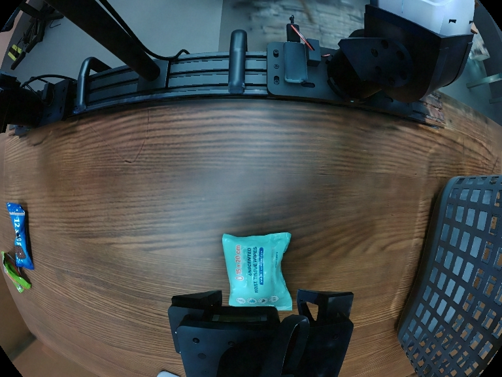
With respect to the gripper tips, the lateral displacement of the light teal packet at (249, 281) is 1.1 cm left.
The camera sees the light teal packet at a depth of 23.6 cm.
Judging by the wrist camera, the tool tip reaches alignment with point (303, 237) by moving up.
The planar move that aligns the end effector with point (43, 201) is 42.2 cm left and 8.5 cm up.
